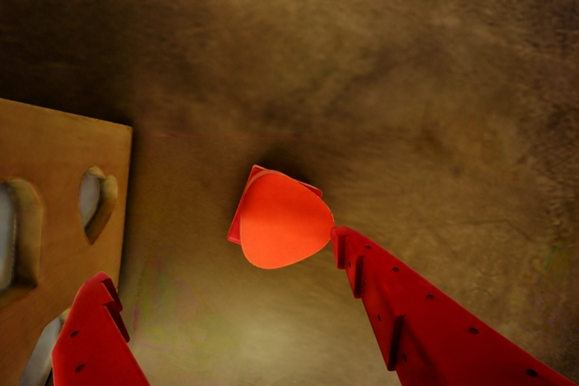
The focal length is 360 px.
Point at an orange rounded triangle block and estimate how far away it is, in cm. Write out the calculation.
Position in the image: (266, 230)
Edge pixels: (253, 264), (305, 187)
Span in the image = √((305 - 253)² + (264 - 187)²) = 93 px
True span ≈ 3.6 cm
Distance from the camera = focal length × true span / span in the image = 360 × 3.6 / 93 = 13.9 cm
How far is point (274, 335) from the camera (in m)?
0.222
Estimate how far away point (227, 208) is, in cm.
21.1
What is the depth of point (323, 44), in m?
0.205
